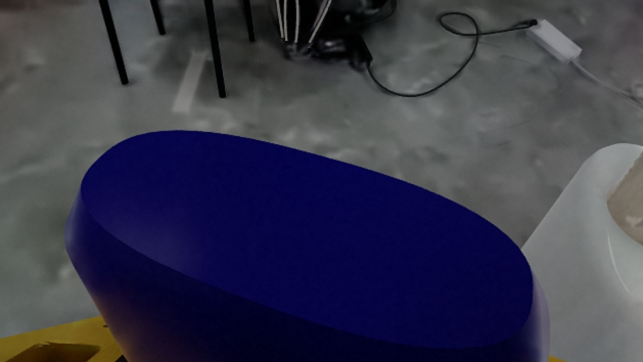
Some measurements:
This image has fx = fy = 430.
Compare the depth of the surface at (280, 142) and the surface at (277, 63). Which is farther? Answer: The surface at (277, 63)
distance camera the surface at (572, 82)
[meters] Roughly is fine. Answer: 1.4 m
Distance of the surface at (225, 37) from the lens (meters)? Roughly is fine. Answer: 1.6 m
The surface at (619, 230) and the surface at (485, 94): which is further from the camera? Answer: The surface at (485, 94)
What's the camera's distance to the surface at (421, 70) (meters)? Roughly is fine. Answer: 1.5 m
For the log: distance between the surface at (277, 63) and the surface at (572, 82) (meters)? Roughly is fine. Answer: 1.0 m
